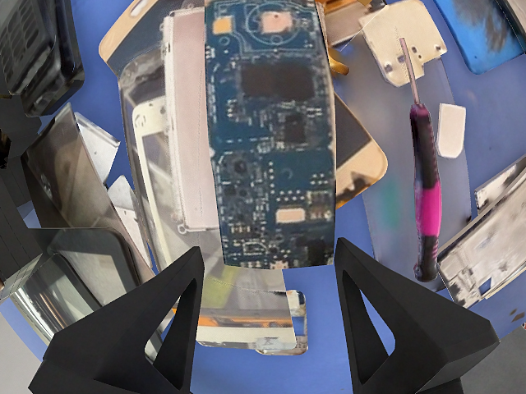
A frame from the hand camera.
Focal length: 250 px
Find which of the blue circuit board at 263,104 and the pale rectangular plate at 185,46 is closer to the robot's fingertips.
The blue circuit board is the nearer one.
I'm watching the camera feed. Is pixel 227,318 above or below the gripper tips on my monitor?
Pixel 227,318 appears below the gripper tips in the 2D image.
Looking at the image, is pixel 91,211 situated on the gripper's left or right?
Confirmed: left.
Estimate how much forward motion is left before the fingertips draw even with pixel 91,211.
Approximately 1.9 cm.
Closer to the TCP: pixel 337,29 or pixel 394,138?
It's pixel 394,138 that's closer.
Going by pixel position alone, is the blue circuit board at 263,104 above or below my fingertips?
The blue circuit board at 263,104 appears above the fingertips in the frame.
